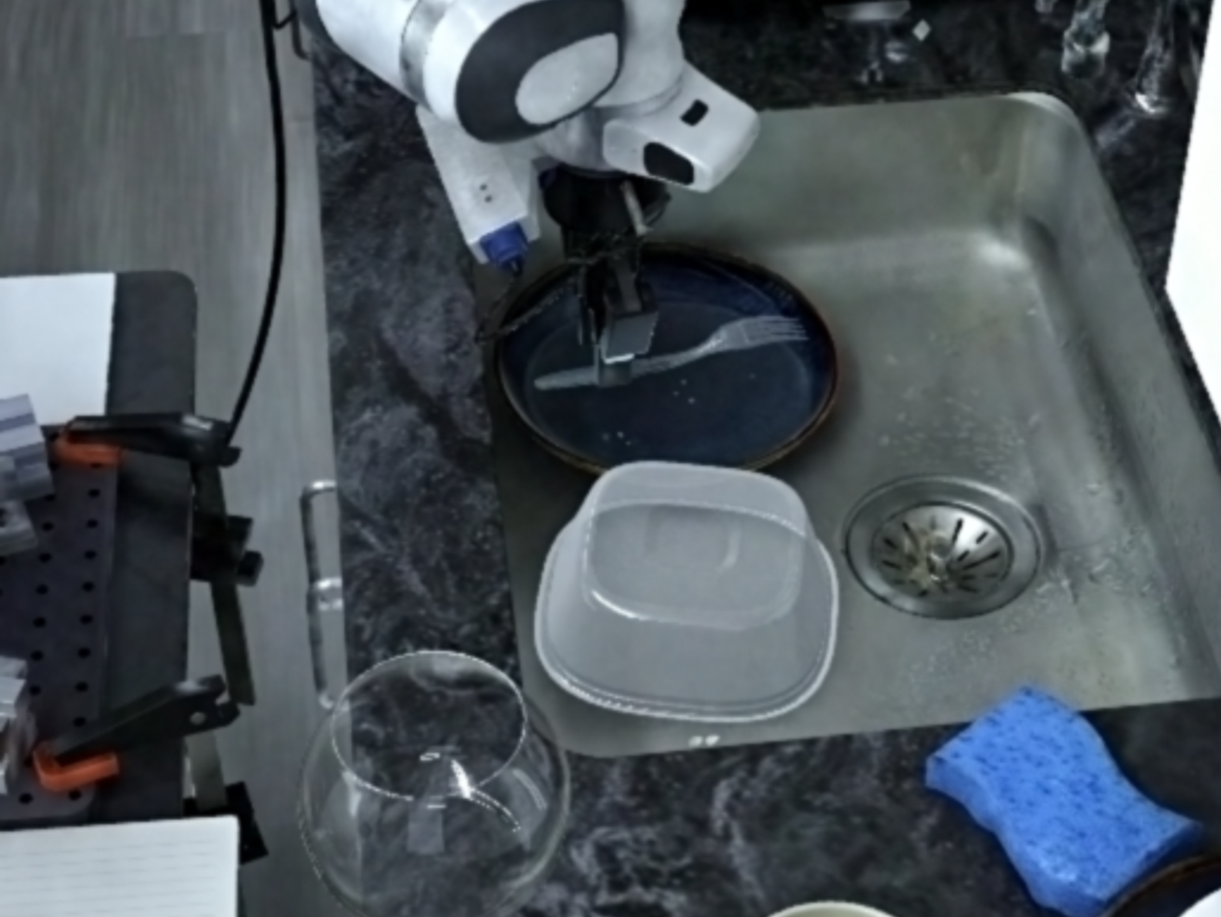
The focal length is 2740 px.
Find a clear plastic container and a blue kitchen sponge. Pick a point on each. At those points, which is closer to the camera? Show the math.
Clear plastic container: pixel (656, 554), depth: about 156.2 cm
Blue kitchen sponge: pixel (1086, 842), depth: about 127.2 cm
Depths: 127.2 < 156.2
Closer: blue kitchen sponge
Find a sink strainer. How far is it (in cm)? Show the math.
Pixel: (970, 554)
Edge pixels: (872, 553), (1009, 553)
Span in the image = 1009 - 872 = 137 px
Real span: about 8.4 cm
Depth = focal length * real span / span in the image = 2740 * 8.4 / 137 = 168.0 cm
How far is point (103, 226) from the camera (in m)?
2.999
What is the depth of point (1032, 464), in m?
1.708
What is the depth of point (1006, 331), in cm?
179.8
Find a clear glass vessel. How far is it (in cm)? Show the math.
Pixel: (386, 775)
Edge pixels: (297, 794), (569, 794)
Span in the image = 569 - 297 = 272 px
Real span: about 12.1 cm
Depth = focal length * real span / span in the image = 2740 * 12.1 / 272 = 121.9 cm
